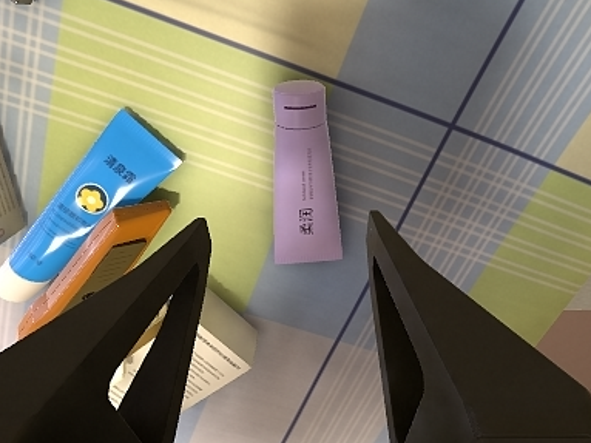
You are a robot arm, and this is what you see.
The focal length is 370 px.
Q: What lateral correction lines the TCP up with point column 222, row 309? (in centimetres) A rough figure will do. Write numbers in words.
A: Six centimetres left.
Q: Would lining up on the blue cream tube seen at column 27, row 272 mean heading right?
A: Nope.
Q: Along the approach axis only, how far from the fingertips to the blue cream tube seen at column 27, row 272? (in centimetres) A rough figure will do. Write numbers in words.
A: Six centimetres.
